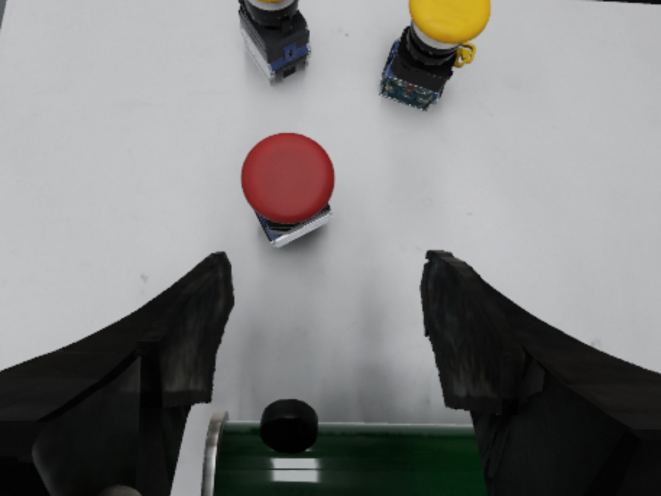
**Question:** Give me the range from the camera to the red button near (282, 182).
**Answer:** Maybe 0.153 metres.

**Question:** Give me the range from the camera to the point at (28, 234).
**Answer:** Maybe 0.216 metres.

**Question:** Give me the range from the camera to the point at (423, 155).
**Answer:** Maybe 0.240 metres.

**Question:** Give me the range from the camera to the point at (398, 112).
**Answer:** Maybe 0.242 metres.

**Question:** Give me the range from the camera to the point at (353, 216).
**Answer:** Maybe 0.232 metres.

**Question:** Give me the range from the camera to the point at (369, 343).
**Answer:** Maybe 0.225 metres.

